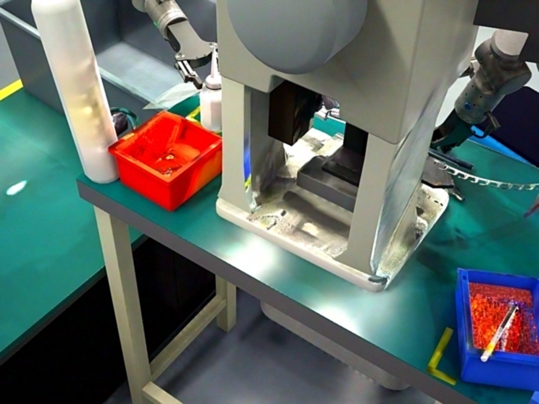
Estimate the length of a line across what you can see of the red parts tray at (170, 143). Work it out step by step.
Physical size ≈ 17.6 cm
Edge pixels: (129, 187), (204, 127)
Size in the image = √((204 − 129)² + (187 − 127)²) = 96 px
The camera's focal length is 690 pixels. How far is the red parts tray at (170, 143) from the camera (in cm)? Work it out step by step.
Distance from the camera = focal length × physical size / size in the image = 690 × 17.6 / 96 = 126.5 cm
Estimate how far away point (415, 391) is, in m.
1.848
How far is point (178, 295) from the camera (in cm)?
180.1
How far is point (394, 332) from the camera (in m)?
0.997
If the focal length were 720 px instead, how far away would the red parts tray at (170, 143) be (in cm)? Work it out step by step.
Distance from the camera = focal length × physical size / size in the image = 720 × 17.6 / 96 = 132.0 cm
